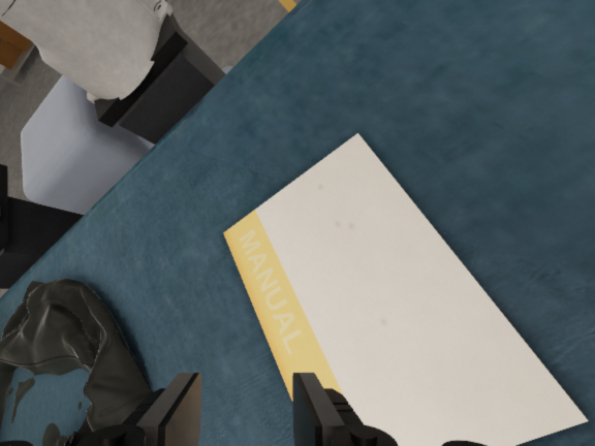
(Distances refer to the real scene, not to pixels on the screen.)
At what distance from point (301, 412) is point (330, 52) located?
0.291 m

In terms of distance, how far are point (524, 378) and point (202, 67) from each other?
49.8 centimetres

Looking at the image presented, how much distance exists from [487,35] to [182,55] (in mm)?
340

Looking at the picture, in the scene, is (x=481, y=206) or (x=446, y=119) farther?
(x=446, y=119)

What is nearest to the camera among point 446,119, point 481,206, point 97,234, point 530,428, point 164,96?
point 530,428

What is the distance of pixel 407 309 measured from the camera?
0.676 ft

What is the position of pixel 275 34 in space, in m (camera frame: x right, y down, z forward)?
(-0.025, -0.199, 0.320)

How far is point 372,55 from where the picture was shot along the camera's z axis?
0.266 m

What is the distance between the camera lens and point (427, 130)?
0.233 metres

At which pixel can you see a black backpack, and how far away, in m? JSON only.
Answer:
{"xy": [43, 341], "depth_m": 0.336}

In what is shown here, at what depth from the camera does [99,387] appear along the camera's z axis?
0.270 meters

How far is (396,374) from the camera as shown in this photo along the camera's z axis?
19.9 centimetres

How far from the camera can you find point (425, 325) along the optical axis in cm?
20.0

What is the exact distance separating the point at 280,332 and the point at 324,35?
270mm

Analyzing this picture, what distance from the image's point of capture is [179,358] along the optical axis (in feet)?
0.918

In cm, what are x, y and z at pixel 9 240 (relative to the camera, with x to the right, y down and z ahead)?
(-56.3, 3.3, 52.7)

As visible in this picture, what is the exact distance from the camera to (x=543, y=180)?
198 millimetres

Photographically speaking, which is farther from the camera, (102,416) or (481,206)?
(102,416)
